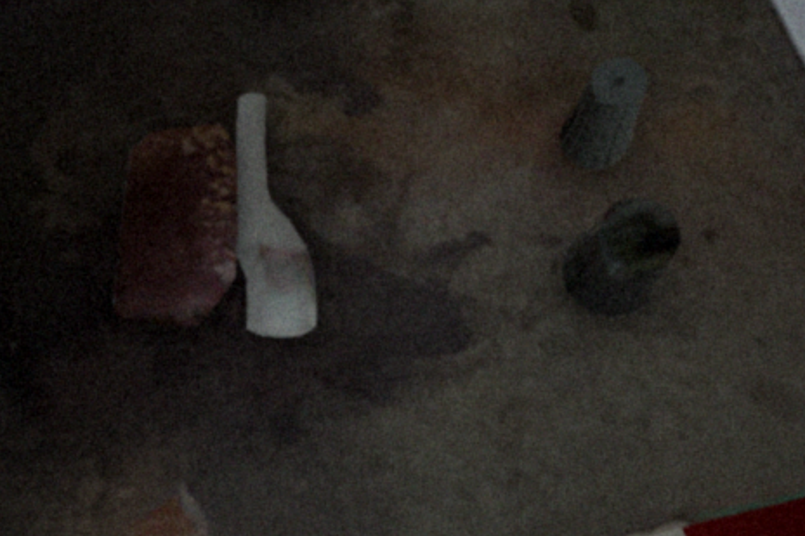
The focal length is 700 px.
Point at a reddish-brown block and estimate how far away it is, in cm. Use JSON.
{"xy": [193, 188], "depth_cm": 35.6}
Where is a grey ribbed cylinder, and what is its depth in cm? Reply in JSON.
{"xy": [585, 129], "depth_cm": 32.8}
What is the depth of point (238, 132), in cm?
37.2
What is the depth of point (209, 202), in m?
0.353
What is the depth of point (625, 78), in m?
0.309
